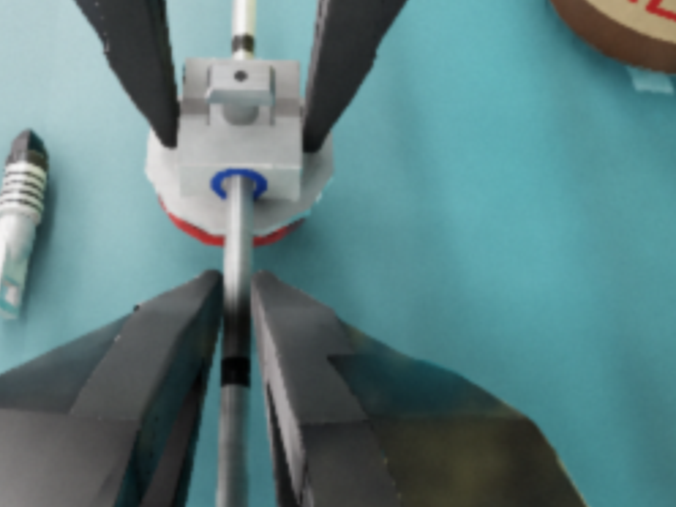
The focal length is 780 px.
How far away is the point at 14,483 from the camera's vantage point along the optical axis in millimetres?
77

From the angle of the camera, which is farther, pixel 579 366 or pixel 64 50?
pixel 64 50

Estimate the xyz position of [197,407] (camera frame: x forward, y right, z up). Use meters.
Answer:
(0.134, -0.025, -0.026)

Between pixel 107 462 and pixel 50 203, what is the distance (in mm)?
147

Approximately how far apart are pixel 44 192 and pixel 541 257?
0.456 feet

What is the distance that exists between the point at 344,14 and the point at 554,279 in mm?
101

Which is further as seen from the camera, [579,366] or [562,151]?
[562,151]

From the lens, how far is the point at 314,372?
0.338ft

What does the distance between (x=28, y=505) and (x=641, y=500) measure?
159 millimetres

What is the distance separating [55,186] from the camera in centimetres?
21.4

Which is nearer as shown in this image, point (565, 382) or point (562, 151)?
point (565, 382)

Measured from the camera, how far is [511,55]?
25.6 centimetres

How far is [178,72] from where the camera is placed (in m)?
0.239

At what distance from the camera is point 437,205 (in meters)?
0.226

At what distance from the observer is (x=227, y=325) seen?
0.518 feet

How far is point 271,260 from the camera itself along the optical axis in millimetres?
212

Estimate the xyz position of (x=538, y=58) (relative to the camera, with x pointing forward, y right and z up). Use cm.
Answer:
(25.7, 6.2, 6.2)
